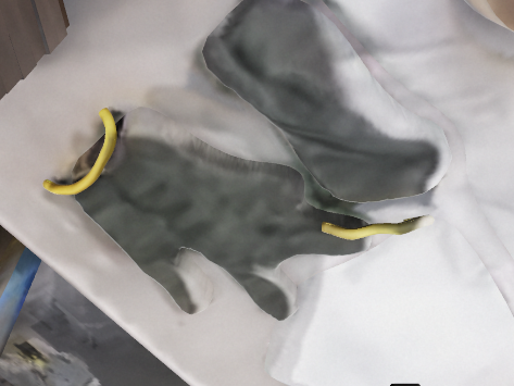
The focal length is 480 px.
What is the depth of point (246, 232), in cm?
32.8
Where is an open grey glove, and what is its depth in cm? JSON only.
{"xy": [171, 195], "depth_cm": 31.8}
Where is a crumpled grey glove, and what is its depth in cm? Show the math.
Position in the image: (295, 79)
Edge pixels: (290, 142), (365, 65)
Apparent size = √((365 − 290)² + (142 − 65)²) = 107 px
Physical size ≈ 6.2 cm
Distance = focal length × physical size / apparent size = 480 × 6.2 / 107 = 27.8 cm
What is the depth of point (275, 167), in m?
0.316
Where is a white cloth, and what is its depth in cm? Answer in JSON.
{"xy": [414, 299], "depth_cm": 36.4}
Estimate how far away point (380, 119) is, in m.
0.276
